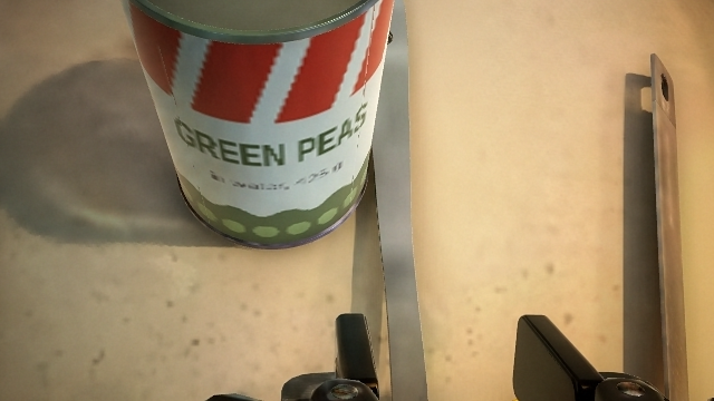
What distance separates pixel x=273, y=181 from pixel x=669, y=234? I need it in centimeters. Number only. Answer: 14.8
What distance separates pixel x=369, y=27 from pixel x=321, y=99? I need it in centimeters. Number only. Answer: 2.3
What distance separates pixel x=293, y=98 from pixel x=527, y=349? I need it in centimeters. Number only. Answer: 8.5
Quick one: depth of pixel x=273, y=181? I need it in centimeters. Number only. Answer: 19.9
